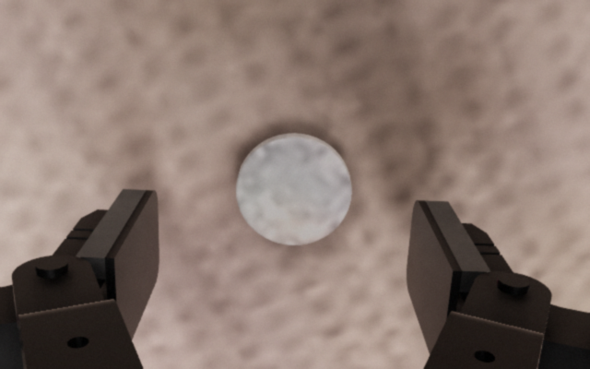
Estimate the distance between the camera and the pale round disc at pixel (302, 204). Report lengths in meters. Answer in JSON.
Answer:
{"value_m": 0.167}
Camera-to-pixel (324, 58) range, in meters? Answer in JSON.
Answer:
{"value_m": 0.162}
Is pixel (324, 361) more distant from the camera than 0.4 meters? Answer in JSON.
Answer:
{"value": false}
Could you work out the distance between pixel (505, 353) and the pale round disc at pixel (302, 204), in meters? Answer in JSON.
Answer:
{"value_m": 0.088}
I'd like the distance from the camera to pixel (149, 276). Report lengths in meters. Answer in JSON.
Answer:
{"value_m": 0.148}
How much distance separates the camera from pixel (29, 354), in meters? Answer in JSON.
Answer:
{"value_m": 0.080}
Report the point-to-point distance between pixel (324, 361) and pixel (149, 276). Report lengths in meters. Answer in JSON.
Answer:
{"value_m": 0.064}
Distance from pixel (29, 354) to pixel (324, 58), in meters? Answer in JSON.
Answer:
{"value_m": 0.103}
